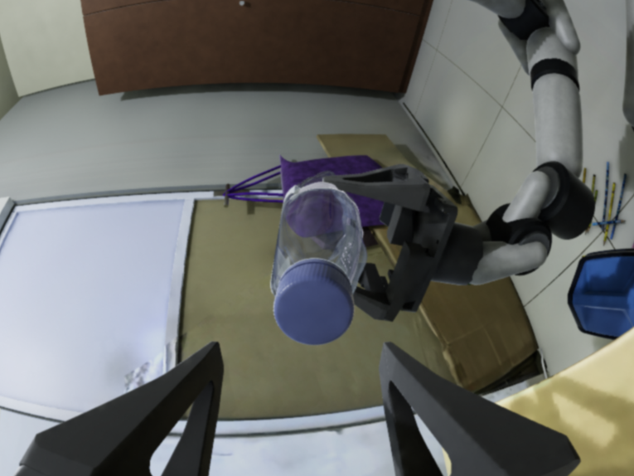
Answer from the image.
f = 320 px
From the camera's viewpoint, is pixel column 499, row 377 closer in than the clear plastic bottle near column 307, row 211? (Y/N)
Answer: N.
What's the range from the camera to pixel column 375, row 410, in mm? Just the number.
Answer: 745
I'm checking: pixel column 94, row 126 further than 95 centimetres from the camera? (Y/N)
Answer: Y.
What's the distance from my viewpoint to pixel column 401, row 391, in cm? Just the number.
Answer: 8.6
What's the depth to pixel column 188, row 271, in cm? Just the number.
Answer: 95.3
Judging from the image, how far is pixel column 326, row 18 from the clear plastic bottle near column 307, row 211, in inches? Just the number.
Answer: 63.6
